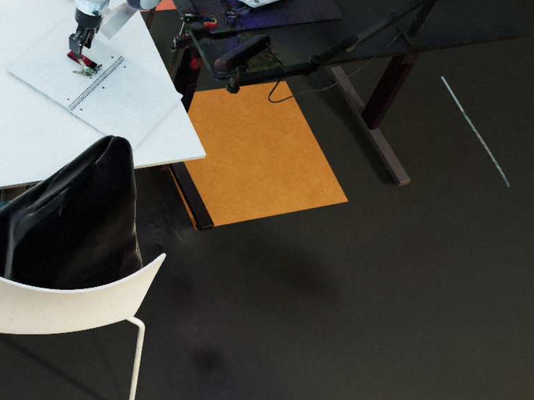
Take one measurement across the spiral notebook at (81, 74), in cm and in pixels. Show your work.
Physical span: about 40.4 cm
Opposite edges: (36, 45), (157, 124)
Apparent span = sqrt((157 - 36)^2 + (124 - 45)^2) = 145 px
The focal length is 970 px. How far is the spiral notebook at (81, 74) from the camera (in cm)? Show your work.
Distance = focal length * physical span / apparent span = 970 * 40.4 / 145 = 270.3 cm
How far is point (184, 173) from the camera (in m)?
3.42
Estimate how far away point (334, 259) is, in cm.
349.3
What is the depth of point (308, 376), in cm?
318.5
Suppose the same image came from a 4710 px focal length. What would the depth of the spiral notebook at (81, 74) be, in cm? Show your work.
Distance = focal length * physical span / apparent span = 4710 * 40.4 / 145 = 1312.3 cm
